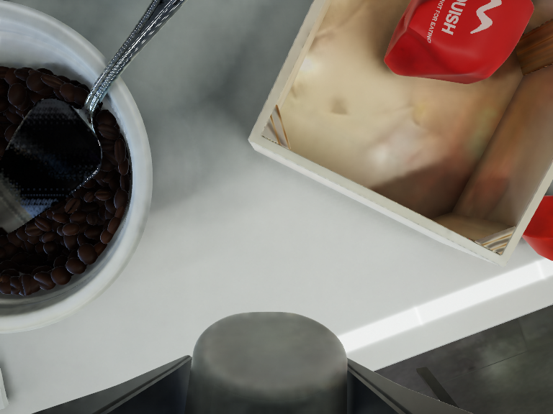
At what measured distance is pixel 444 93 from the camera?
20.9 centimetres

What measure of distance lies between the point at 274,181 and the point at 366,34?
0.103 meters

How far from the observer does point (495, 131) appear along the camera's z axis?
211 millimetres

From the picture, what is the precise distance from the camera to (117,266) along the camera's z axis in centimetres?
16.5

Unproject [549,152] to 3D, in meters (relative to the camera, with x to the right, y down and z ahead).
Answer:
(0.126, -0.025, 0.160)

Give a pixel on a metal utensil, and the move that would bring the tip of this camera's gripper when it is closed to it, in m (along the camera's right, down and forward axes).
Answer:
(52, 172), offset (-0.115, -0.067, 0.080)

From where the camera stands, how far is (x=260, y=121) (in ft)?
0.503

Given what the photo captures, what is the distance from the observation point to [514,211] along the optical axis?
165 millimetres

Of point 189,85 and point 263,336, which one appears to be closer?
point 263,336

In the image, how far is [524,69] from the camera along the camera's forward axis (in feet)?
0.676

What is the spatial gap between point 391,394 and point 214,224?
171 mm

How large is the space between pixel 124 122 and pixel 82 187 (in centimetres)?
5.4

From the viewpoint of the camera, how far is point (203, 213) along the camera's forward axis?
0.220 meters

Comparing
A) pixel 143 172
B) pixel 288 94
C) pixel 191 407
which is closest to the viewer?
pixel 191 407

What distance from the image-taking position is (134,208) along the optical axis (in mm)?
164

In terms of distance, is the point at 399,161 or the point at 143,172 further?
the point at 399,161

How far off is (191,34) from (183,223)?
0.116m

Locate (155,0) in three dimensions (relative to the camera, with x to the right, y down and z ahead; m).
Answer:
(-0.048, -0.081, 0.136)
